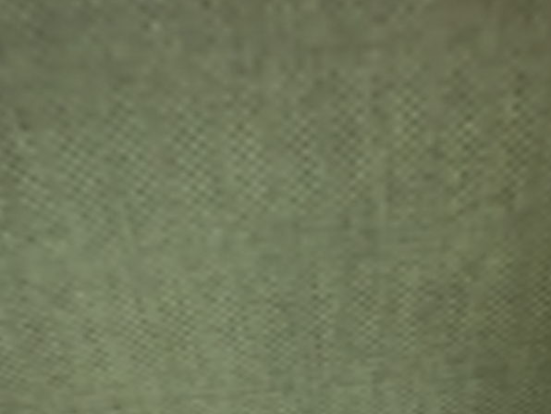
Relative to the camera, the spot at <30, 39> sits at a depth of 17.4 centimetres.
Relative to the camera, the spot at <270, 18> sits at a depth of 17.3 centimetres.
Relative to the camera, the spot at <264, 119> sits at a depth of 18.9 centimetres.
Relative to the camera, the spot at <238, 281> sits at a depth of 22.1 centimetres.
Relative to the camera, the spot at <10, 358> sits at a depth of 23.7 centimetres.
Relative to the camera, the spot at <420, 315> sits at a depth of 23.3 centimetres.
